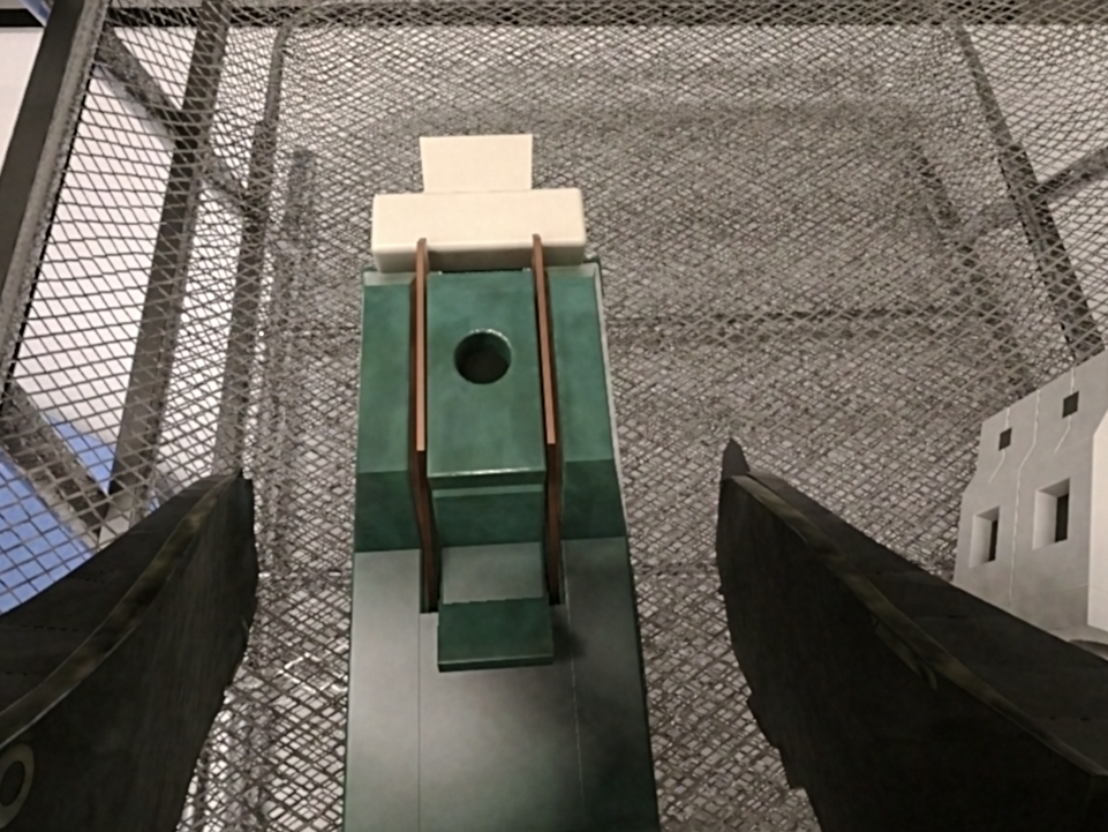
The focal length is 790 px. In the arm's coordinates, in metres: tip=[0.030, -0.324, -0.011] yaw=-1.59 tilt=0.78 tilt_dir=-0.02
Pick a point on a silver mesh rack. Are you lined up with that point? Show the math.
Silver mesh rack: pixel (65, 13)
Going straight down, the gripper lands at: (501, 517)
Gap right in the image ≈ -0.078 m
Gap up in the image ≈ 0.085 m
Image right, in the arm's axes = (cos(yaw), sin(yaw)) = (cos(-1.59), sin(-1.59)) = (-0.019, -1.000)
Image up, in the arm's axes = (-sin(yaw), cos(yaw)) = (1.000, -0.019)
Move = gap right × image right + gap up × image up = -0.078 × (-0.019, -1.000) + 0.085 × (1.000, -0.019) = (0.086, 0.076) m
Target = tip + move = (0.030, -0.324) + (0.086, 0.076) = (0.116, -0.248) m
Length of the move = √(0.086² + 0.076²) = 0.115 m
Lined up (within 0.02 m)? 0.115 ≥ 0.02, so no
